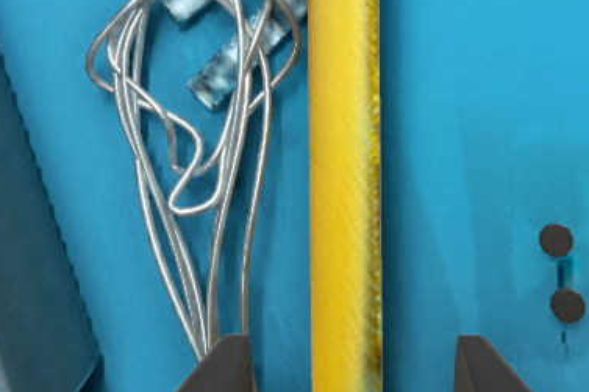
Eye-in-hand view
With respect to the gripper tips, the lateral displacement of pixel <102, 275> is 1.3 inches left.
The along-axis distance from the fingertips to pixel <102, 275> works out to 0.8 inches.
